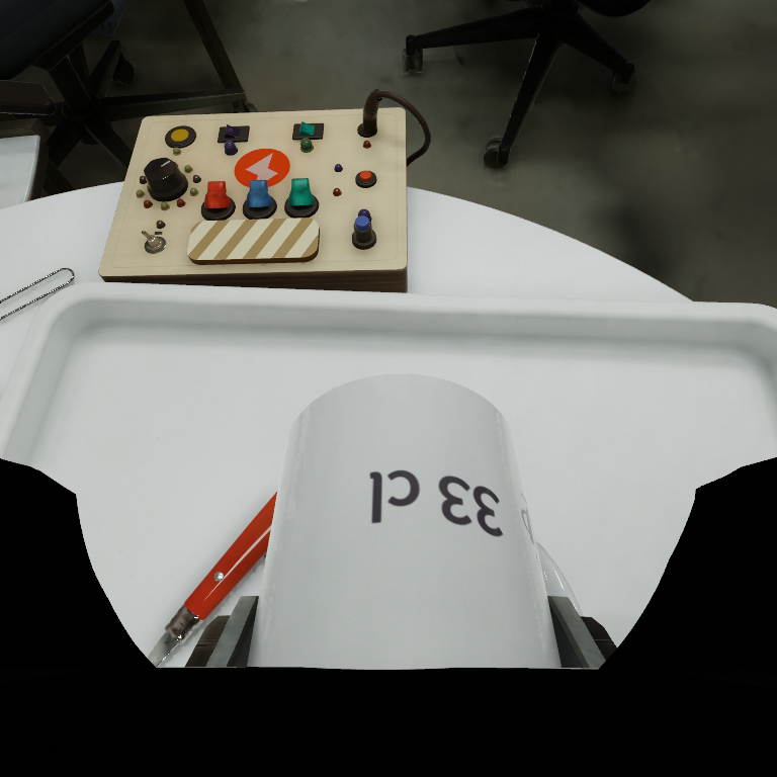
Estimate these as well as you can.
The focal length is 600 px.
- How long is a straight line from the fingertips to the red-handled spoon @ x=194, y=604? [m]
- Approx. 0.153 m
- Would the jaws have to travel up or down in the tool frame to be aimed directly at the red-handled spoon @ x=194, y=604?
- Down
